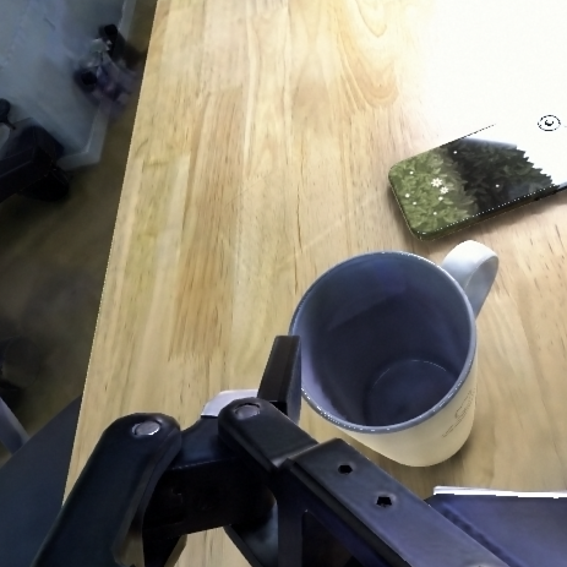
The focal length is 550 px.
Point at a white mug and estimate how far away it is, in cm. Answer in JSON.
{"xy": [410, 398], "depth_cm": 33.8}
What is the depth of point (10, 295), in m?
1.449
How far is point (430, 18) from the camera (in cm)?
53.1
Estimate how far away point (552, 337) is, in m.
0.344
